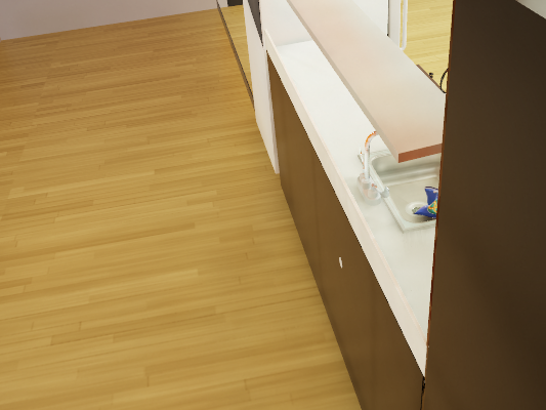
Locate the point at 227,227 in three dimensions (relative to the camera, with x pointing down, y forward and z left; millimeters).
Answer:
(122, 3446, 249)

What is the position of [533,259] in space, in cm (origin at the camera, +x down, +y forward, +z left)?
(7.6, 85.9, -36.0)

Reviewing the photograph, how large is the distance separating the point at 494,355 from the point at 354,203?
35.33 inches

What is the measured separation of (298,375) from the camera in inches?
101.97

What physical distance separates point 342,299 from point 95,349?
3.895 ft

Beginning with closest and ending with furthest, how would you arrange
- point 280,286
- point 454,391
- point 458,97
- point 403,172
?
point 458,97 < point 454,391 < point 403,172 < point 280,286

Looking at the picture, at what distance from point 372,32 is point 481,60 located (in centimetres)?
108.0

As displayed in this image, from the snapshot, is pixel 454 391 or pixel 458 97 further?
pixel 454 391

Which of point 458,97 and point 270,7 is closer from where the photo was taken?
point 458,97

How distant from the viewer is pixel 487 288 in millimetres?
1031

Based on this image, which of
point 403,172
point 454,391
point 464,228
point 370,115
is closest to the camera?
point 464,228

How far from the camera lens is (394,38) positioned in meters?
3.420

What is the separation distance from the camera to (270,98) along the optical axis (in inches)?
137.37

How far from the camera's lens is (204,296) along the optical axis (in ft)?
9.911

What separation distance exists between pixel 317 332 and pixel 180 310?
0.667 meters

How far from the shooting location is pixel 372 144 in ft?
7.768

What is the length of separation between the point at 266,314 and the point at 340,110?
996 millimetres

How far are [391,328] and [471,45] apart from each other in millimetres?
981

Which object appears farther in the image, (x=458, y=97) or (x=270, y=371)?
(x=270, y=371)

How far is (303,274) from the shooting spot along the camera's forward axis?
3.081 meters

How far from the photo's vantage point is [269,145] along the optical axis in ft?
12.494

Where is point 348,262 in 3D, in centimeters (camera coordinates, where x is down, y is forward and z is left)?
(19.9, 213.5, -26.0)

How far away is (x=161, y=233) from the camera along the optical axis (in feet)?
11.348
